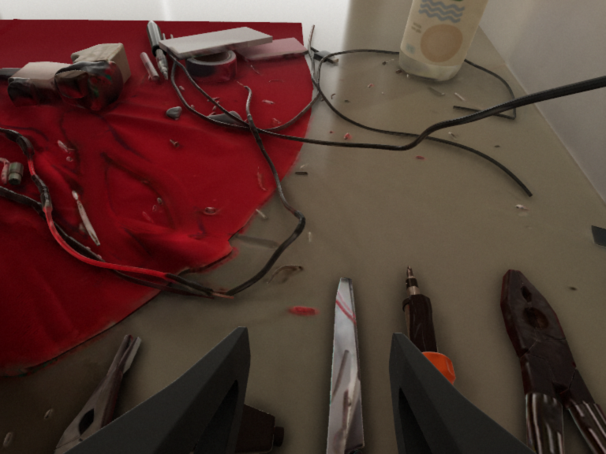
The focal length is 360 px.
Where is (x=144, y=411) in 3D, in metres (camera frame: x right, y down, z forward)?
(-0.029, 0.033, 0.064)

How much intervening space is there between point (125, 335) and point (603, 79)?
252 mm

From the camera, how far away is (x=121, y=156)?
31.5cm

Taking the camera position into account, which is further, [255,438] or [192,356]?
[192,356]

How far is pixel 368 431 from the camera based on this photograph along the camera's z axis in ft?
0.606

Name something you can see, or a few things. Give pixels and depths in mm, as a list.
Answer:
- dark combination pliers [523, 314]: 229 mm
- thin black wire [387, 132]: 379 mm
- needle nose pliers [102, 405]: 173 mm
- flat white box [236, 40]: 443 mm
- red wire [193, 286]: 222 mm

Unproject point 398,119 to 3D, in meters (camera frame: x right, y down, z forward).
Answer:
(0.107, -0.122, 0.404)

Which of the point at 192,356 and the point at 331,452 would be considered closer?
the point at 331,452

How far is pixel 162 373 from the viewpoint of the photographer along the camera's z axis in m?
0.195

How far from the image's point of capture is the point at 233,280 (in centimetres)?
23.9

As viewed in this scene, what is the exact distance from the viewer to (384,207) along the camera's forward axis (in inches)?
11.88

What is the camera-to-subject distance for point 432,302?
24.2 cm

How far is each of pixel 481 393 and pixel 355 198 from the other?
0.168 meters

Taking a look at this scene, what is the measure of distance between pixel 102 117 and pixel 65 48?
18.2 cm

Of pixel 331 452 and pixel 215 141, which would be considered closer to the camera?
pixel 331 452

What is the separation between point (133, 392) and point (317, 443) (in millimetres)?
99

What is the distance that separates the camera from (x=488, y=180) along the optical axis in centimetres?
34.1

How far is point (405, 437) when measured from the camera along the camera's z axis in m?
0.088
